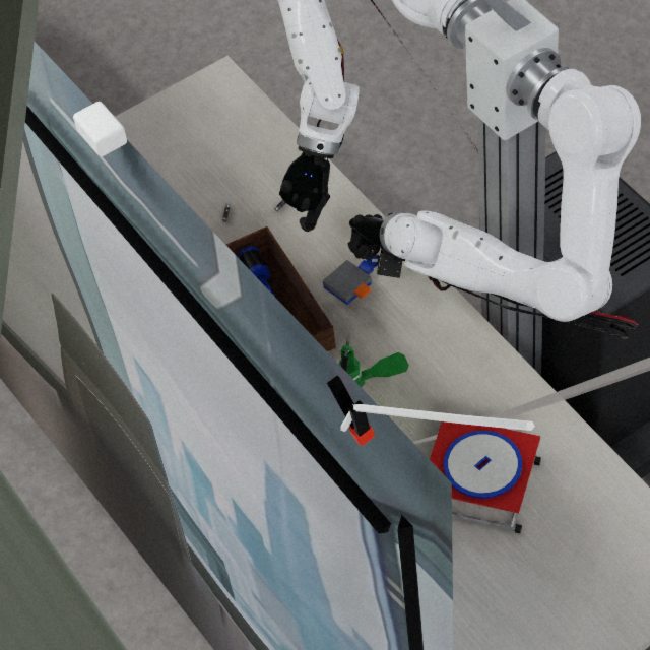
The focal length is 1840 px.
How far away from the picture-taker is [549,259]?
366.2 cm

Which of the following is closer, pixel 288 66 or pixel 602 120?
pixel 602 120

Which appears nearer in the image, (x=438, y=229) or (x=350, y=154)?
(x=438, y=229)

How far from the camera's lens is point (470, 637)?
10.094 feet

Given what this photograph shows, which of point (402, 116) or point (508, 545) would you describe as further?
point (402, 116)

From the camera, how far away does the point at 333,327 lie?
11.454 ft

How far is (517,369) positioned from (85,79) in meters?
2.033

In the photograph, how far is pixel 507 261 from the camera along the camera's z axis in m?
3.178

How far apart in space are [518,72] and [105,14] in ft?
7.523

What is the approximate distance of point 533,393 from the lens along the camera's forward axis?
3.362 m

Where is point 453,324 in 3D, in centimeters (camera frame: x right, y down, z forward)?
(24.3, -0.1, 347.2)

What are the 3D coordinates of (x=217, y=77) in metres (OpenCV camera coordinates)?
(-0.229, -0.527, 3.918)

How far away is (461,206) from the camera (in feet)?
15.142

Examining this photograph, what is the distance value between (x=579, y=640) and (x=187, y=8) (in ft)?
8.649

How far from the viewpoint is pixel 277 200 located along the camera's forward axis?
369.5 centimetres

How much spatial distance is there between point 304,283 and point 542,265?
0.541m

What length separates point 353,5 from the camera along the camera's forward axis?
5.085 m
